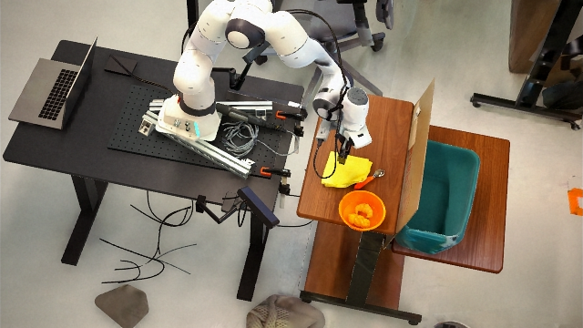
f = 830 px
The camera's distance to the orange bowl at 348,202 comes out to 2.92 m.
The camera's distance to the laptop at 61,87 comes out to 3.18 m.
The camera's distance to the coiled grey cable at 251,144 comes out to 3.03 m.
The camera's distance to the lumpy braided toy at 356,220 comes out to 2.86 m.
The camera's distance to the brown cardboard sheet at 416,148 comes out to 3.01 m.
The camera's distance to pixel 410,135 comes out to 3.15 m.
The 3D distance between the coiled grey cable at 251,144 and the lumpy braided toy at 356,220 comes to 0.48 m.
